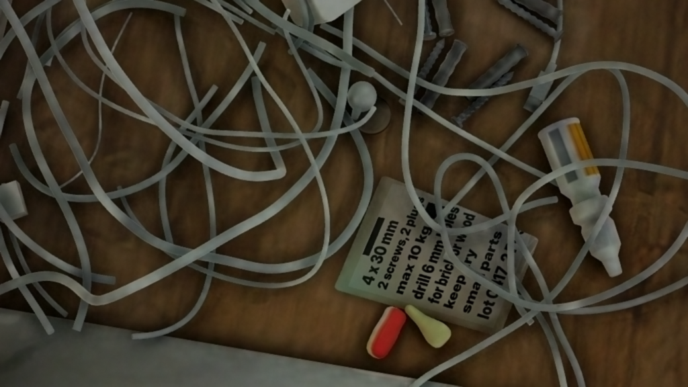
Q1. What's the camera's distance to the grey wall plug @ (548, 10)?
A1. It's roughly 77 cm from the lens.

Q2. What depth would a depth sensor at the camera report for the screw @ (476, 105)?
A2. 77 cm.

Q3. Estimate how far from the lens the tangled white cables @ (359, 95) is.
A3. Depth: 76 cm.

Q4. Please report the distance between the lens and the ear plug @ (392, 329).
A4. Maybe 74 cm.

